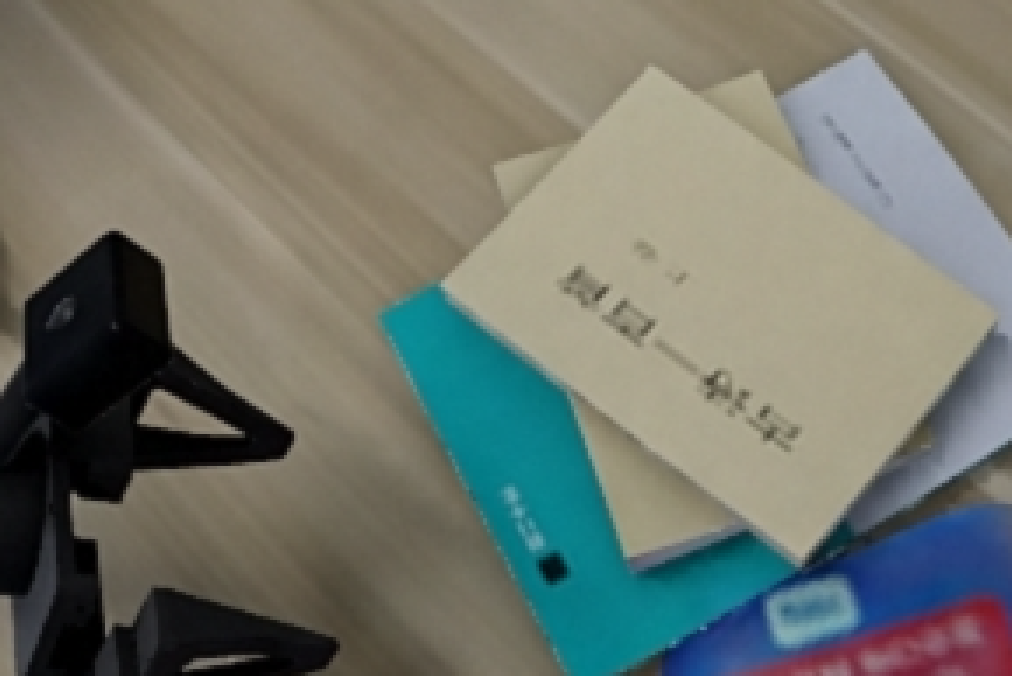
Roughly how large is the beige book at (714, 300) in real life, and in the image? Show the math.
True size ~ 19.1 cm
Opposite edges: (549, 175), (903, 444)
Size in pixels = sqrt((903 - 549)**2 + (444 - 175)**2) = 445 px
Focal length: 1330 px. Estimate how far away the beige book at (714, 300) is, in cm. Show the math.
Distance = focal length * true size / size in pixels = 1330 * 19.1 / 445 = 57.1 cm
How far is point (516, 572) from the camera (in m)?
0.561
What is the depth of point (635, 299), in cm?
55.7
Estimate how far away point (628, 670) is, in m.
0.547
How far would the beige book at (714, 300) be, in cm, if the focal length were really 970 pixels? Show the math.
Distance = focal length * true size / size in pixels = 970 * 19.1 / 445 = 41.6 cm
